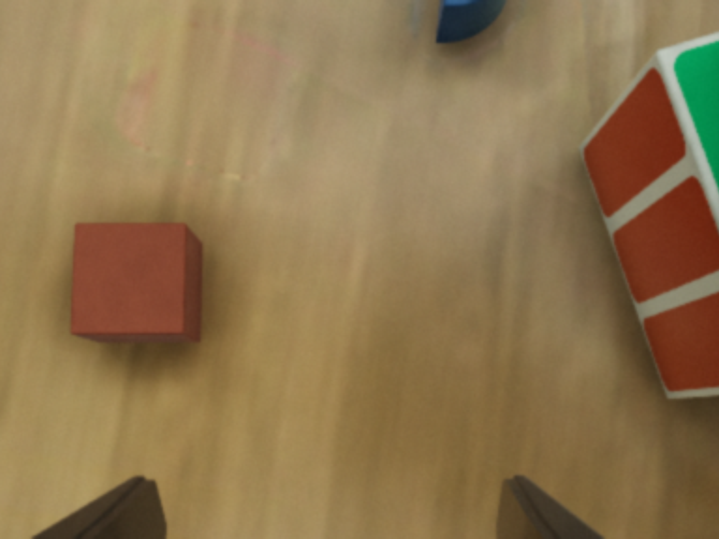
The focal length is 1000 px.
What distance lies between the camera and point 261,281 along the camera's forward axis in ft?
0.83

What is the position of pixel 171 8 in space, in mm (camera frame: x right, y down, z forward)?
(-50, -69, 264)

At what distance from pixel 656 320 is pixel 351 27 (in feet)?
0.36

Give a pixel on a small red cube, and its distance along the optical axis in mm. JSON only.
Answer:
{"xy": [120, 285], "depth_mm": 226}

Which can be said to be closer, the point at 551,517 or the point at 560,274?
the point at 551,517

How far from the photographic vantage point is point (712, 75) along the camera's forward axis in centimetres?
18.9

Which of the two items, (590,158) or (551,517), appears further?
(590,158)

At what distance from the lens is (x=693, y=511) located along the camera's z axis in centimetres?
24.4

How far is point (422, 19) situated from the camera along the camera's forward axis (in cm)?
26.4

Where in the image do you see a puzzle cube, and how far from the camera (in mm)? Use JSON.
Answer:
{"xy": [663, 131], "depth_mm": 198}

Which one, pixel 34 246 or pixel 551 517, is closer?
pixel 551 517

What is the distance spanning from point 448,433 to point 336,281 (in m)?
0.05

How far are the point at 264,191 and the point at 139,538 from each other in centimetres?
15.1

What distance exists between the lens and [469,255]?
0.25 metres

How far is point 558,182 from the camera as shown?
25.7cm

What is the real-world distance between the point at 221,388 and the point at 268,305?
2.4 centimetres

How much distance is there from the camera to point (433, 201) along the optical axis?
0.26 meters

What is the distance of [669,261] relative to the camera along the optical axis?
217mm

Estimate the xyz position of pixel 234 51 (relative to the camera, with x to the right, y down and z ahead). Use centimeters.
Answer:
(-3.3, -5.7, 26.2)
